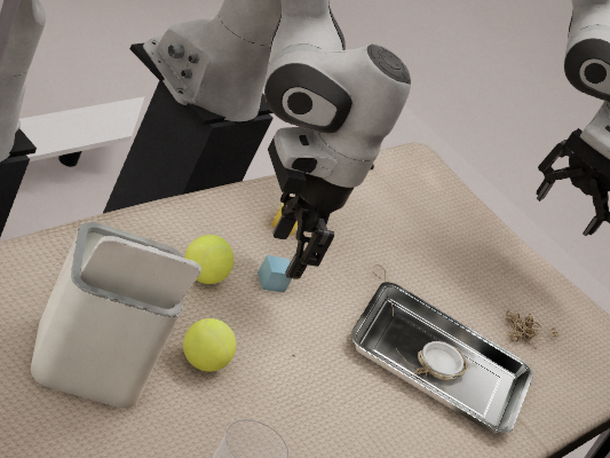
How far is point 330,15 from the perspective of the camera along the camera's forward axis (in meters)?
1.879

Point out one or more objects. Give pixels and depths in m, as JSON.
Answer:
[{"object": "blue cube", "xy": [274, 279], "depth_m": 1.990}, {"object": "yellow tennis ball", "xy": [200, 348], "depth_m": 1.776}, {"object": "white trash bin", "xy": [102, 282], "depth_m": 1.616}, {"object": "round white container", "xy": [434, 357], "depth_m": 2.030}, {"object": "silver metal tray", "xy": [496, 410], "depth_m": 2.005}]

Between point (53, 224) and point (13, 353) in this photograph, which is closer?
point (13, 353)

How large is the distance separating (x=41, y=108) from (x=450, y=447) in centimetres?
172.4

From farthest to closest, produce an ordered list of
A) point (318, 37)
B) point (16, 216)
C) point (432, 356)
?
1. point (16, 216)
2. point (432, 356)
3. point (318, 37)

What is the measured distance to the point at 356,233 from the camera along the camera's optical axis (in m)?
2.205

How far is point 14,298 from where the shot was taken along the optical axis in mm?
1776

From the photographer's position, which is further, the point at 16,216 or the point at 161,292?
the point at 16,216

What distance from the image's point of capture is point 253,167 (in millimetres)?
3491

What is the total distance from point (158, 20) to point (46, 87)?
1.853ft

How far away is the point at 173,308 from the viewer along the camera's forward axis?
163.1cm

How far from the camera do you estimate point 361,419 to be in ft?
6.142

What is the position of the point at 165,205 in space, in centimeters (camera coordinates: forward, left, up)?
(205.5, 20.1, 3.4)

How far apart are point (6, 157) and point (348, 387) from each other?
57.2cm

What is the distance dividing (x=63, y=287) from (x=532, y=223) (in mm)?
2385

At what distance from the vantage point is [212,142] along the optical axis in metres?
2.298

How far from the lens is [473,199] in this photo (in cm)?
242.9

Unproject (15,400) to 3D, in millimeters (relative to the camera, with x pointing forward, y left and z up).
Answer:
(1646, 335, -198)
